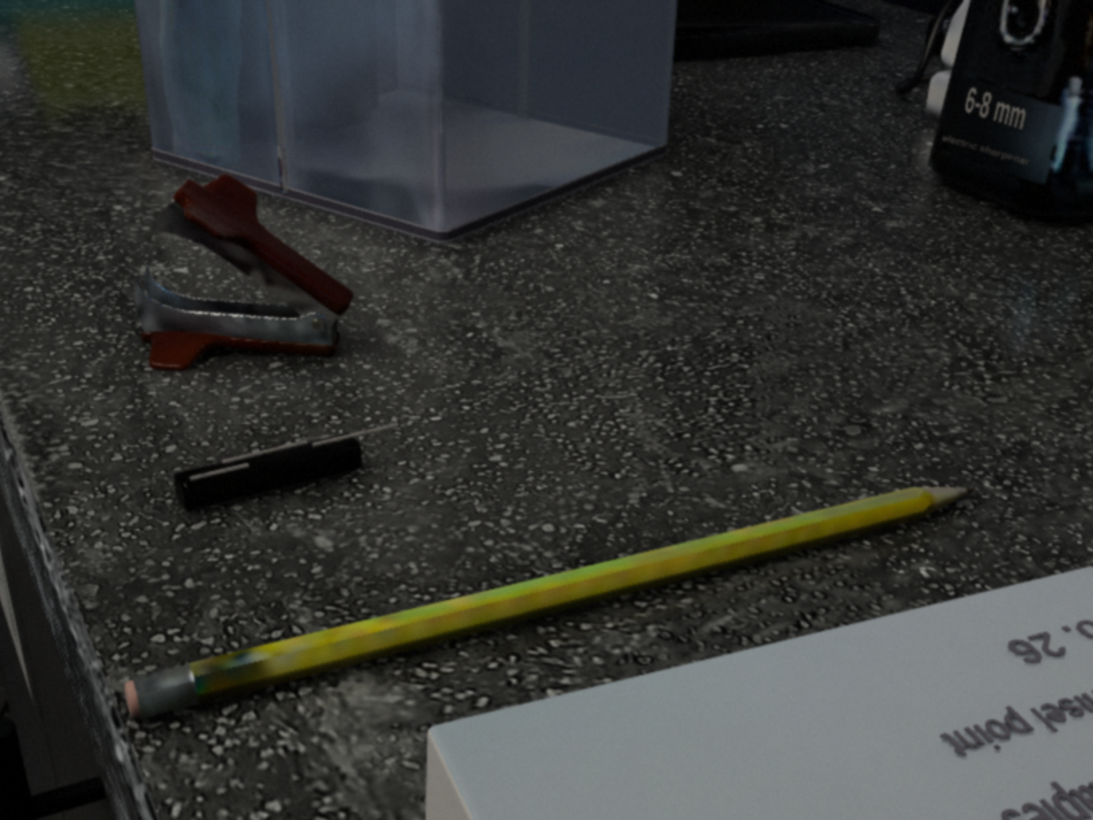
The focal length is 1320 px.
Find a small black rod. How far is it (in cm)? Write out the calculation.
Pixel: (271, 467)
Edges: (175, 493), (360, 447)
Apparent size = √((360 − 175)² + (493 − 447)²) = 191 px
Physical size ≈ 4.4 cm
Depth = focal length × physical size / apparent size = 1320 × 4.4 / 191 = 30.4 cm
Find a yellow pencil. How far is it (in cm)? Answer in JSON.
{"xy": [187, 690], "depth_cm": 23.6}
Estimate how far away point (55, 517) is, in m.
0.294
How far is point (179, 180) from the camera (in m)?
0.501
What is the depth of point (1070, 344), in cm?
40.2
